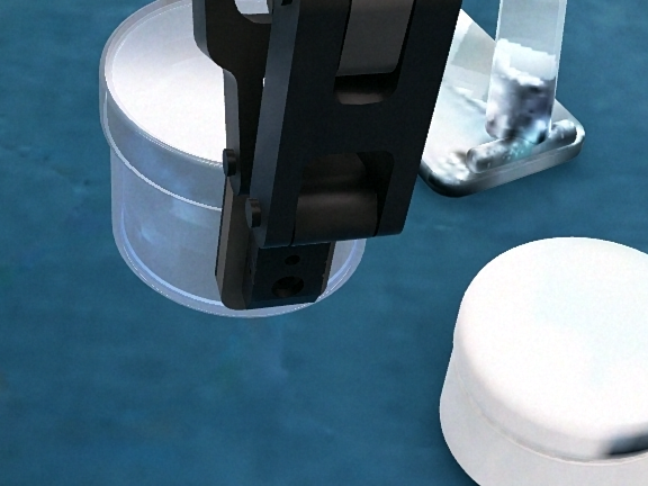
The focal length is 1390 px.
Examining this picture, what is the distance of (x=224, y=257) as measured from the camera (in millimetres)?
271

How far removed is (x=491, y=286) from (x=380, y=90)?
184 millimetres

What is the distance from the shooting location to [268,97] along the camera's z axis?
0.22m

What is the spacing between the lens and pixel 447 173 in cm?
47.4

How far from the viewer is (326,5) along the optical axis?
0.633 feet

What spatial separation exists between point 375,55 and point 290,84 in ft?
0.04

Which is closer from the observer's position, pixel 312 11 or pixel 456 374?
pixel 312 11

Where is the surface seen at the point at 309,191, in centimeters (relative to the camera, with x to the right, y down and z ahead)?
(-0.2, -0.8, 22.9)

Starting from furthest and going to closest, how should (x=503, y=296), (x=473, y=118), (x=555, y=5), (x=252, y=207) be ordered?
(x=473, y=118) → (x=555, y=5) → (x=503, y=296) → (x=252, y=207)

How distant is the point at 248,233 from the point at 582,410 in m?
0.13

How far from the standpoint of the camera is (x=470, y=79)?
0.51m

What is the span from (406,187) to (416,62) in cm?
2.8

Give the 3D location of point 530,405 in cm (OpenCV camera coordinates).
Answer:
(5.3, 4.2, 35.9)

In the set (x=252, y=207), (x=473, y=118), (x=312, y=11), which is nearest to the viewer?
(x=312, y=11)

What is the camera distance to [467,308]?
0.38 meters

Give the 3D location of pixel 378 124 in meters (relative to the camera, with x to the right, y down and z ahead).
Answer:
(0.008, -0.018, 0.214)

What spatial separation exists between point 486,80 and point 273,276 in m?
0.27

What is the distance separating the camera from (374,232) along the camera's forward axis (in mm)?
234

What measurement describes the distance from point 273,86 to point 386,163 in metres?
0.03

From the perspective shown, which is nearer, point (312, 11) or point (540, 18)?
point (312, 11)

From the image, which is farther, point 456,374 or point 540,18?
point 540,18

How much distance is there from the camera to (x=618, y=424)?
357mm

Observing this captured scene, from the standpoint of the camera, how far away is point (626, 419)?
0.36m
